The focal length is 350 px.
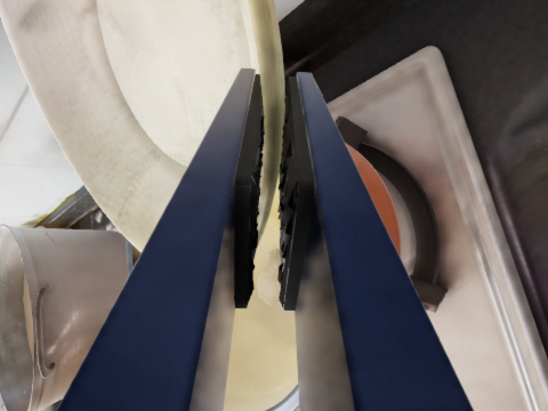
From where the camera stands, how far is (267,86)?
0.066 m

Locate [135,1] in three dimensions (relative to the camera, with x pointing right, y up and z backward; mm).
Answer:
(-53, 77, -131)

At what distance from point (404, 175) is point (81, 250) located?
1.354 feet

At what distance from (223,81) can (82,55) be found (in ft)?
0.325

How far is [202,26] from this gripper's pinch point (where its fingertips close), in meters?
0.048

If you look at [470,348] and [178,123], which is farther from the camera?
[470,348]

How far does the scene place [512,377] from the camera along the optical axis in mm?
264

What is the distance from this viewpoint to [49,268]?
0.414 meters

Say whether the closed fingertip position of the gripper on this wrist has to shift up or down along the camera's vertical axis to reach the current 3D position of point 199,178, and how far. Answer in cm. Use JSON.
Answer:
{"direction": "down", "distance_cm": 1.8}

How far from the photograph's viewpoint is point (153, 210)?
0.569 ft

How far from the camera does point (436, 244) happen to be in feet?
0.956

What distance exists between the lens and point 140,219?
175 millimetres

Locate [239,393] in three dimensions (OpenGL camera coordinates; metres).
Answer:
(-0.024, -0.128, -0.236)

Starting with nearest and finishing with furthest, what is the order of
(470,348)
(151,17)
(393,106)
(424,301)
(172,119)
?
(151,17), (172,119), (424,301), (470,348), (393,106)

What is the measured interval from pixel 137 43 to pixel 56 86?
65mm

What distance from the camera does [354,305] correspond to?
1.06 inches

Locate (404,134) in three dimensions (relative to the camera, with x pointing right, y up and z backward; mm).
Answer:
(119, 65, -315)

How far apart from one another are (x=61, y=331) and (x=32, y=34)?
13.82 inches

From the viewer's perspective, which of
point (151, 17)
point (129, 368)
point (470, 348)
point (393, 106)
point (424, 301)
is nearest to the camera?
point (129, 368)

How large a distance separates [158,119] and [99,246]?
0.393 metres

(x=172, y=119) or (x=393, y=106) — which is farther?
(x=393, y=106)

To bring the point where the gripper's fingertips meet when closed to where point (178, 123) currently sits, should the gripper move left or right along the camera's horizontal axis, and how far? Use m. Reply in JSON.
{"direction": "left", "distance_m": 0.040}

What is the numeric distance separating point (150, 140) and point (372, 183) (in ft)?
0.479

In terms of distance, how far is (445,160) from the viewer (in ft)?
0.958

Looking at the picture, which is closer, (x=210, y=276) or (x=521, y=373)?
(x=210, y=276)

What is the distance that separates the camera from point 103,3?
5.81 inches

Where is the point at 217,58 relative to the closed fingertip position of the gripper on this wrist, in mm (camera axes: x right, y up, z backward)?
(-18, 27, -23)
